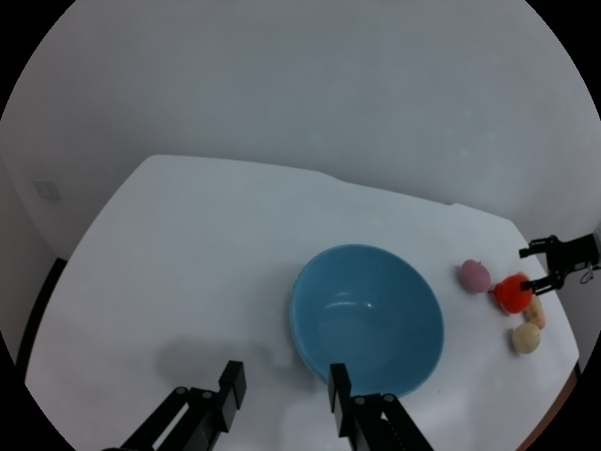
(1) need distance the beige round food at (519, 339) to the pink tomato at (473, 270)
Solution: 16.3 centimetres
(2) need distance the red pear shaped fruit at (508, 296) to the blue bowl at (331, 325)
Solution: 34.5 centimetres
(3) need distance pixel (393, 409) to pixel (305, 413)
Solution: 15.1 centimetres
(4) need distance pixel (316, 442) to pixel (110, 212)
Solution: 40.6 centimetres
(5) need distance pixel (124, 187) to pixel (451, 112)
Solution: 67.4 centimetres
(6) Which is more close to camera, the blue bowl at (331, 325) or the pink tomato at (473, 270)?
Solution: The blue bowl
